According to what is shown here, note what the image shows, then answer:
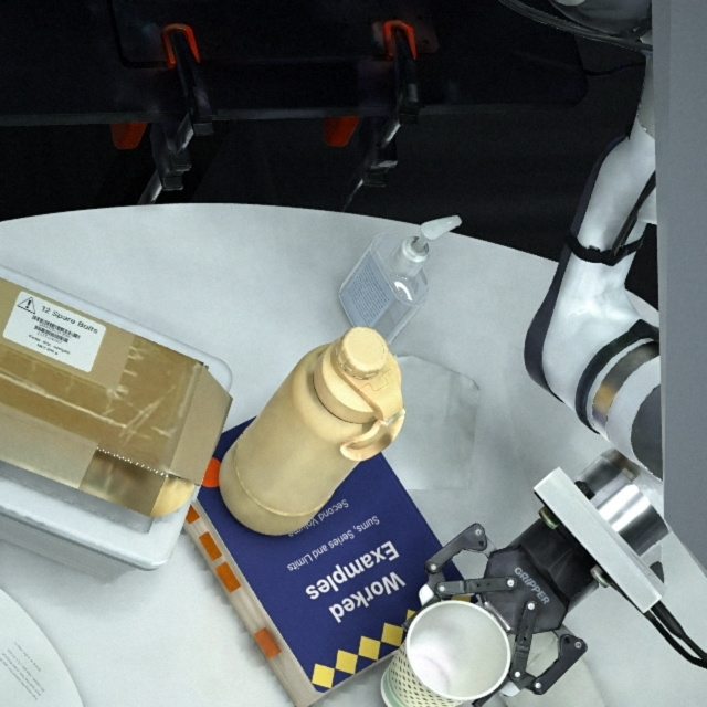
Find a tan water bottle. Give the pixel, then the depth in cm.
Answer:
[259,485], 198.1 cm

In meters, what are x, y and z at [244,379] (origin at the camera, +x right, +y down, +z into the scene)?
(-0.099, 0.024, 2.155)

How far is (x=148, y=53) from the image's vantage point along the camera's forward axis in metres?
2.08

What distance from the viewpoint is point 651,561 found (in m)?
1.99

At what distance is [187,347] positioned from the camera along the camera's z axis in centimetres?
200.9

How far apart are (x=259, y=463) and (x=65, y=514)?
168 millimetres

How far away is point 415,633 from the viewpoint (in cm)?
199.9

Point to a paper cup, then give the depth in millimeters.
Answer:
(447, 663), 2041 millimeters

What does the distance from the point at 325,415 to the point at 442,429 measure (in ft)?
1.14

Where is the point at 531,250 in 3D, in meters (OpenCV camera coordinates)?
(0.244, -0.141, 3.236)

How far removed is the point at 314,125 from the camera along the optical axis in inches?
126.03

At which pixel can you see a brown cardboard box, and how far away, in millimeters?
[93,399], 1893 millimeters

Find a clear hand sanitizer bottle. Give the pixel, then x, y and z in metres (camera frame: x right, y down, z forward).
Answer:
(386, 263), at (0.029, -0.081, 2.133)

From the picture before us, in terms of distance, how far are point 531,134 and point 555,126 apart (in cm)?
4.1

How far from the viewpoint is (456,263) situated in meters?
2.29

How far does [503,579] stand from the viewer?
6.435ft

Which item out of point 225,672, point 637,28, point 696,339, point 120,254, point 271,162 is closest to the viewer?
point 696,339

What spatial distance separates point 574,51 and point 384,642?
60.4 centimetres

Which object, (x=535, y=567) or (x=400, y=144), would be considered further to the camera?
(x=400, y=144)

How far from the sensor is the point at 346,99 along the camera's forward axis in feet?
7.04

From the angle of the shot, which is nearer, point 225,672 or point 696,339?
point 696,339
